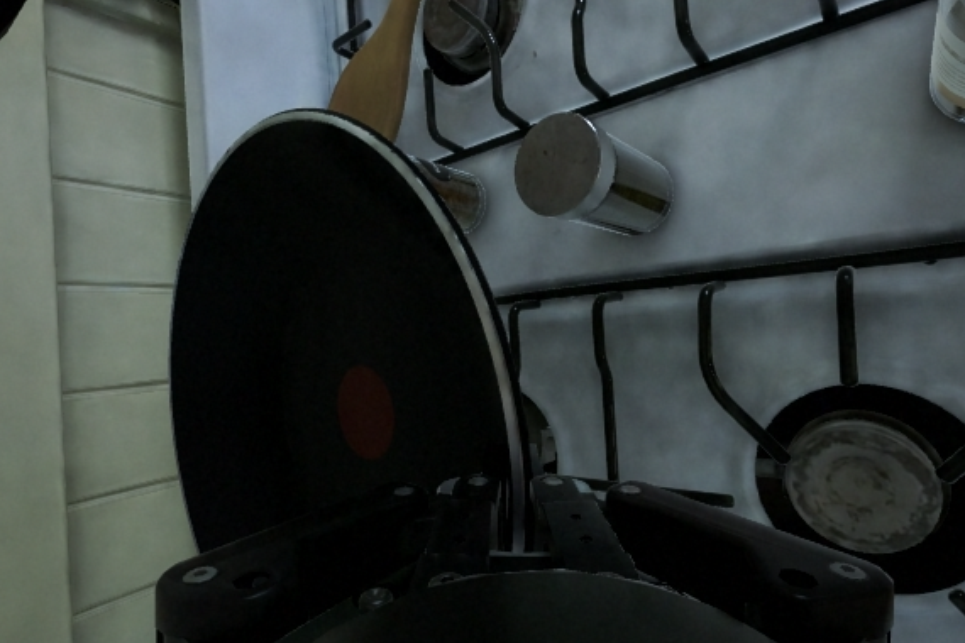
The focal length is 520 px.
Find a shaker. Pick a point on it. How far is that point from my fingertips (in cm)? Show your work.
Where the fingertips would meet: pixel (511, 472), depth ≈ 17.9 cm
Shaker: pixel (639, 202), depth ≈ 25.4 cm
Forward = object depth − fingertip depth = 25.4 − 17.9 = 7.5 cm
Right of the fingertips ≈ 6.4 cm
Down from the fingertips ≈ -11.1 cm
Distance = √(forward² + right² + down²) = √(7.5² + 6.4² + (-11.1)²) = 14.8 cm
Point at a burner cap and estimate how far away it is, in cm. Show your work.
Location: (876, 505)
Opposite edges: (843, 546), (884, 424)
Size in pixels = √((884 − 843)² + (546 − 424)²) = 129 px
True size ≈ 6.1 cm
Depth = focal length × true size ÷ size in pixels = 520 × 6.1 ÷ 129 = 24.6 cm
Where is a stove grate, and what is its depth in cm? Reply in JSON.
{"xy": [845, 313], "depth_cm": 21.7}
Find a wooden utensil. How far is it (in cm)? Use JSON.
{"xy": [380, 70], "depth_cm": 37.3}
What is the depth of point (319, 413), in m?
0.286
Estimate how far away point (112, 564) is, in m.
0.412
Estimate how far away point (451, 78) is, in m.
0.490
